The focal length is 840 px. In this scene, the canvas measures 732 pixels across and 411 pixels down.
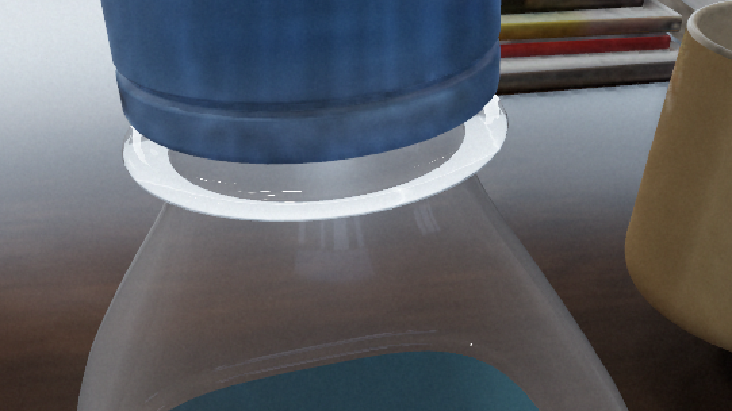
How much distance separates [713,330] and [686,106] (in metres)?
0.067

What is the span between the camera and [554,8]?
57.0cm

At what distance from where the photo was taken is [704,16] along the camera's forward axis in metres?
0.259

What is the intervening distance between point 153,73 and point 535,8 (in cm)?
54.1

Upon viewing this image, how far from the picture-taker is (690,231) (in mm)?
244

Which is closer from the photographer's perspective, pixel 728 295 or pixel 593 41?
pixel 728 295

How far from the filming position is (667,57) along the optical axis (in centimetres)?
55.3

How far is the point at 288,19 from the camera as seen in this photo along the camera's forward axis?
2.04 inches

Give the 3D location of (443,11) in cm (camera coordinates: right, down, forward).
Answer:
(0.5, -1.3, 5.5)

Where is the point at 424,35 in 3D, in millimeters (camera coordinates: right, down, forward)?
(4, -11, 55)

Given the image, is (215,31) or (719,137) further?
(719,137)

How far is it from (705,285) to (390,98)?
21.3 centimetres

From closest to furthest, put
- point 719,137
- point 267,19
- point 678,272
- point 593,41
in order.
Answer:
point 267,19, point 719,137, point 678,272, point 593,41

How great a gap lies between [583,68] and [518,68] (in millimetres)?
42

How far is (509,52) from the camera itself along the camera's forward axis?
550 mm

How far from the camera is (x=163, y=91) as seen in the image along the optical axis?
57 mm

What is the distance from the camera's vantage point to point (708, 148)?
233mm

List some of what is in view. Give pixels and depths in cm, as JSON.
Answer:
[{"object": "yellow book", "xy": [563, 23], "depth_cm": 55.4}, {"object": "dark book", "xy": [597, 0], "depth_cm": 57.3}]
